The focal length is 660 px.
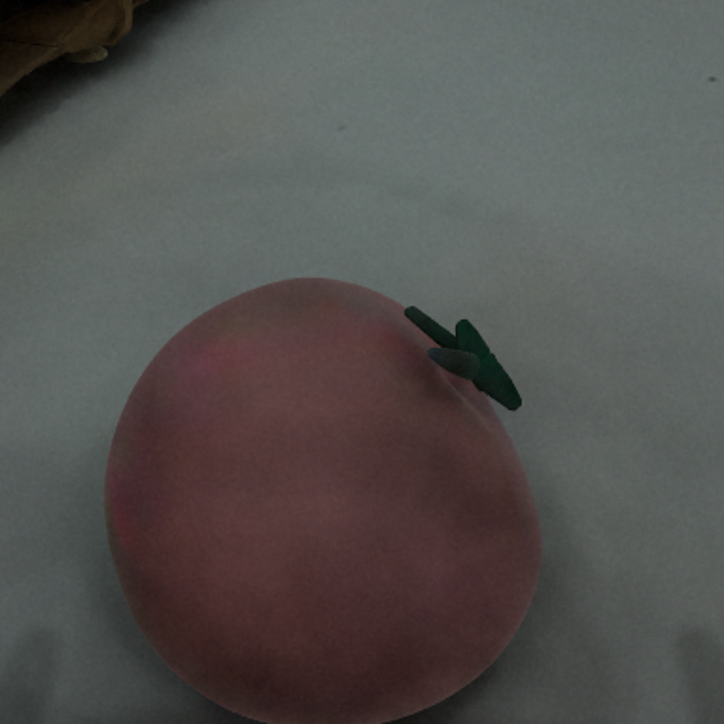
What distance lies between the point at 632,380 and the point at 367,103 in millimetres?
130

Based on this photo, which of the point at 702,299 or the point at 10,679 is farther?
the point at 702,299

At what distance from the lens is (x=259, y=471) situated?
68 mm

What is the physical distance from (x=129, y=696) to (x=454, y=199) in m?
0.145

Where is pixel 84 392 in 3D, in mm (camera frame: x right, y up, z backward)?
(-60, -7, -139)

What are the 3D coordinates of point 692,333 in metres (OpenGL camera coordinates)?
(0.077, 0.006, -0.157)

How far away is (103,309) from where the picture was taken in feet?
0.509

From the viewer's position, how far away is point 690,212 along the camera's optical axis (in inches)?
7.35

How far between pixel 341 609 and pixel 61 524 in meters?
0.073

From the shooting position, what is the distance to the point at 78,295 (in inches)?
6.21

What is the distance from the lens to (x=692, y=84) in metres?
0.234

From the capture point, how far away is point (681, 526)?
0.408 ft

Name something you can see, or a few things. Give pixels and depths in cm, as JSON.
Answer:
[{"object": "round pinkish-red toy", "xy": [401, 507], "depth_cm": 6.9}]

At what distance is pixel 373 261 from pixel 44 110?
128mm

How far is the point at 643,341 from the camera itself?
0.507 feet

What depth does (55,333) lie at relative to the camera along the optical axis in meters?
0.150

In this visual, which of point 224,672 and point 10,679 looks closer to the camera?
point 224,672

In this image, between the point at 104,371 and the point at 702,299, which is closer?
the point at 104,371
